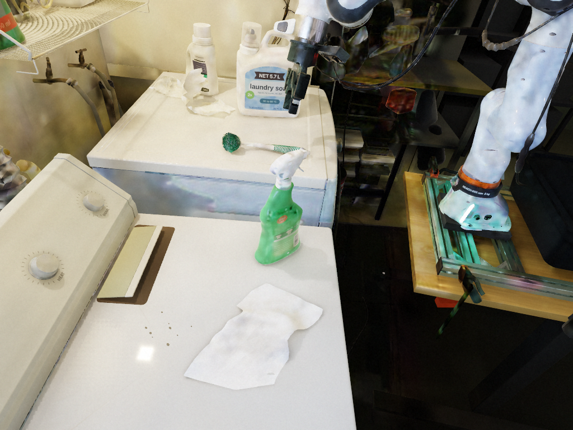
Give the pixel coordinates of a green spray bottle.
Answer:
(285,213)

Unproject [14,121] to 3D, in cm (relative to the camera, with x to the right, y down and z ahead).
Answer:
(-82.0, -28.2, 101.0)

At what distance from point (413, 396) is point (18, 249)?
5.108 feet

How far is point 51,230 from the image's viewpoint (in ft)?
2.078

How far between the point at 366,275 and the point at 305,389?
1488 millimetres

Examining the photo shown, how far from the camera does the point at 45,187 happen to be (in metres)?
0.667

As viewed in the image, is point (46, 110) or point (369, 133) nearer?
point (46, 110)

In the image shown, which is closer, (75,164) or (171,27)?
(75,164)

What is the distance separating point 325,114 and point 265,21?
50.3 centimetres

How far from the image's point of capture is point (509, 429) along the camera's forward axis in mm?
1320

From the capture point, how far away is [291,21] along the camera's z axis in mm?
813

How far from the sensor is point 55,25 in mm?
807

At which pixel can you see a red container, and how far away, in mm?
(401,102), 1774 mm

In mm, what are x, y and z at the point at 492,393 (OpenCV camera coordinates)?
(763, 663, 1244)

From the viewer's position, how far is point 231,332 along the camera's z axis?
0.627 metres

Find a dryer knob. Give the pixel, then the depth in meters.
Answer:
(38, 270), 0.569 meters

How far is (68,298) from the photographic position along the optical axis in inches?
23.51

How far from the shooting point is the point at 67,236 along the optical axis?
2.136ft

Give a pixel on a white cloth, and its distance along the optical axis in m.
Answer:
(252, 345), 0.613 m

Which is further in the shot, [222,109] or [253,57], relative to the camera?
[222,109]

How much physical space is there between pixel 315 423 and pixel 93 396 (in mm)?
356
